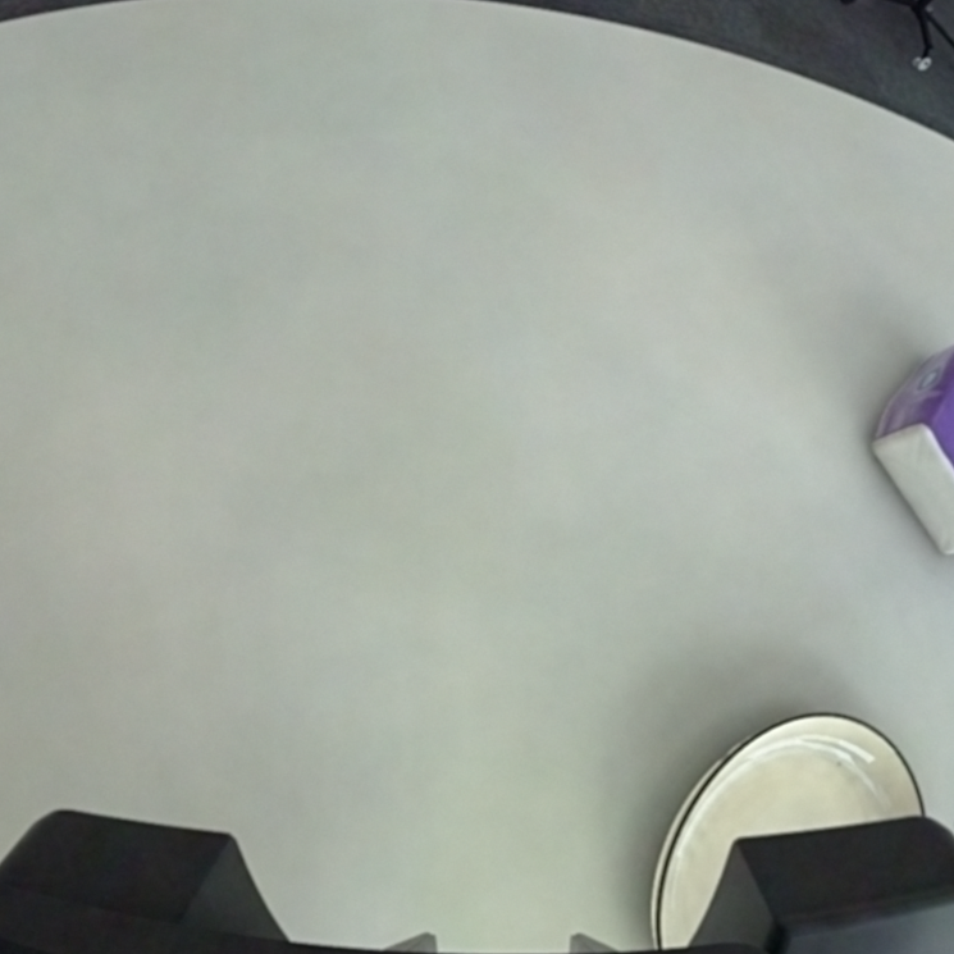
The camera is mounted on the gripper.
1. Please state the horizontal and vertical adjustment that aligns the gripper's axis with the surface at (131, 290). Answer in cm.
left by 20 cm, then up by 17 cm
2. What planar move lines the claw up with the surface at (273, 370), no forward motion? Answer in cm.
left by 12 cm, then up by 12 cm
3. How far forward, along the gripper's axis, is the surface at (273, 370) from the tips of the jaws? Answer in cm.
22 cm
